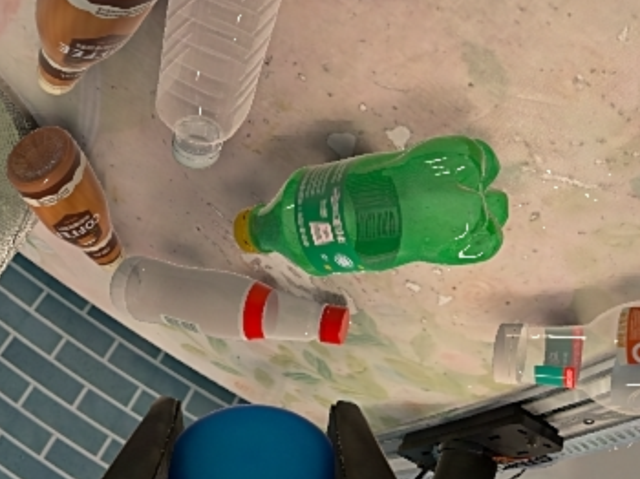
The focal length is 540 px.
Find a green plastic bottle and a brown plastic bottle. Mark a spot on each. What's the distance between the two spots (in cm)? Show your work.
Green plastic bottle: at (437, 216), depth ≈ 22.9 cm
Brown plastic bottle: at (90, 17), depth ≈ 22.7 cm
Difference in the image plane ≈ 17.8 cm
Depth difference = 22.9 - 22.7 = 0.2 cm
Straight-line distance = √(difference in the image plane² + depth difference²) = √(17.8² + 0.2²) = 17.8 cm
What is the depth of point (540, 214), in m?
0.28
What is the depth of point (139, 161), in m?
0.40
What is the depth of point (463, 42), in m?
0.23
